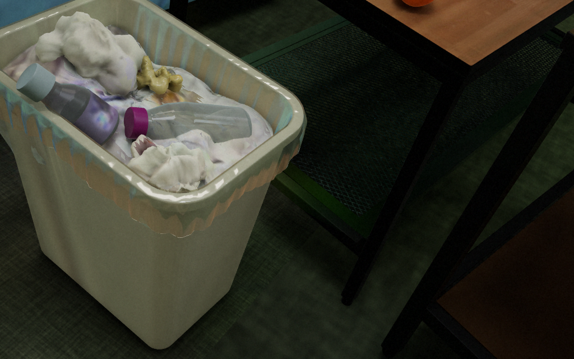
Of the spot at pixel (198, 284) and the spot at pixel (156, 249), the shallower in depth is the spot at pixel (156, 249).
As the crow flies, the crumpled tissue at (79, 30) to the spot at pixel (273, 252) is 488 millimetres.
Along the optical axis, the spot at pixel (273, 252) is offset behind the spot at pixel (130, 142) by 336 millimetres.
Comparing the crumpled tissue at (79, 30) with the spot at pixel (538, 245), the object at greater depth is the spot at pixel (538, 245).
